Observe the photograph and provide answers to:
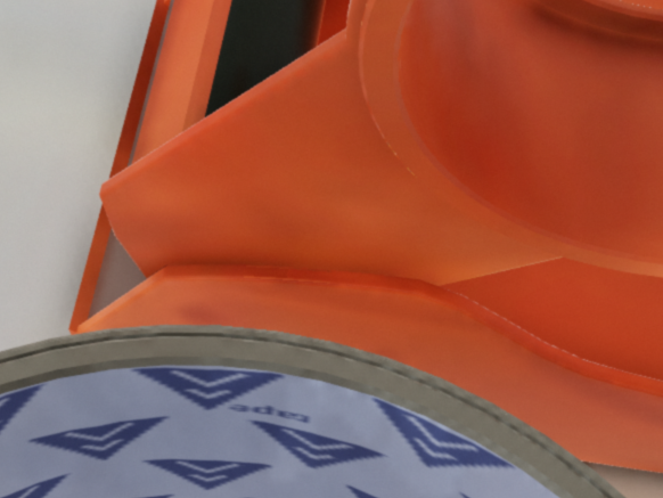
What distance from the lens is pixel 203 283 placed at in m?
0.177

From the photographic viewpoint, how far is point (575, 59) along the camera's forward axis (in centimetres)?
17.0

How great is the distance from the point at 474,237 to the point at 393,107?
0.029m

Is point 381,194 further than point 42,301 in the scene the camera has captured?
No

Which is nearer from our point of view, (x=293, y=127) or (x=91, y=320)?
(x=293, y=127)

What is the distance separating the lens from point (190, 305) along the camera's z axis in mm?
184

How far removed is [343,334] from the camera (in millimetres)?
185

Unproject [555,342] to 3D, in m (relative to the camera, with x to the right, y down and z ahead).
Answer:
(0.037, 0.015, 0.219)

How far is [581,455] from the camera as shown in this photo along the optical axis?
0.209 m

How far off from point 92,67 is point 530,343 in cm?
10.7

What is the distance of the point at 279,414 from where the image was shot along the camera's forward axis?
9.9cm

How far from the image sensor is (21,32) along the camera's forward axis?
0.248 meters

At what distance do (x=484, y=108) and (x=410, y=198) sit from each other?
0.045ft

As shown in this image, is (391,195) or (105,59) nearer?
(391,195)

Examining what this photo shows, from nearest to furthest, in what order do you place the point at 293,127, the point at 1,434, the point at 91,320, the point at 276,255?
the point at 1,434 < the point at 293,127 < the point at 276,255 < the point at 91,320

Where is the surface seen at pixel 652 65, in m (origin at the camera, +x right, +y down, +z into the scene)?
(0.041, -0.024, 0.172)

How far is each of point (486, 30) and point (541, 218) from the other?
2.4 centimetres

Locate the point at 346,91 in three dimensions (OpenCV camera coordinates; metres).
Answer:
(0.002, -0.017, 0.140)

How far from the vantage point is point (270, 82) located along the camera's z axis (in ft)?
0.466

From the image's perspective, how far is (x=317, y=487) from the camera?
0.367 ft

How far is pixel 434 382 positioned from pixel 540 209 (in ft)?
0.222

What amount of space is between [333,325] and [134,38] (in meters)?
0.091

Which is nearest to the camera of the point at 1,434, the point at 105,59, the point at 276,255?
the point at 1,434
